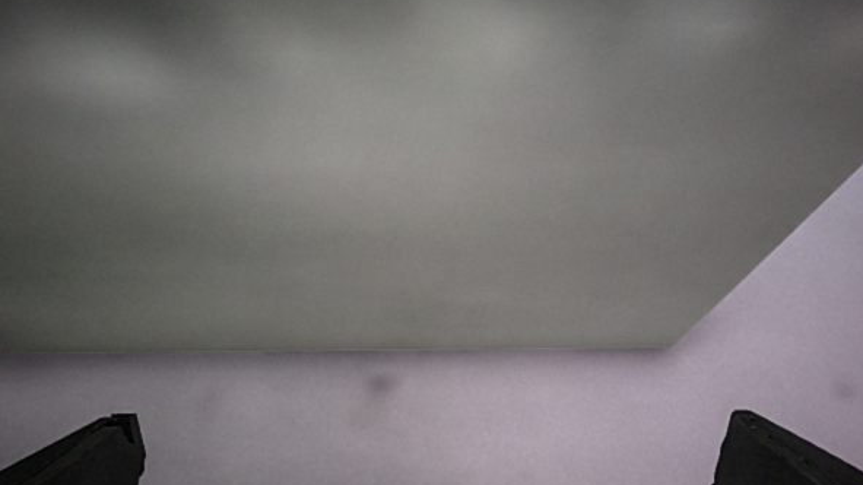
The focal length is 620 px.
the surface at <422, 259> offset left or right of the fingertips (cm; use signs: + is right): -0.3
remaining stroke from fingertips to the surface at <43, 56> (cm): 2.4
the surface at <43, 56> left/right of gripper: left
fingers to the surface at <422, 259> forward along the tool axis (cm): 5.8
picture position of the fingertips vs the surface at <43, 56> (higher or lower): lower
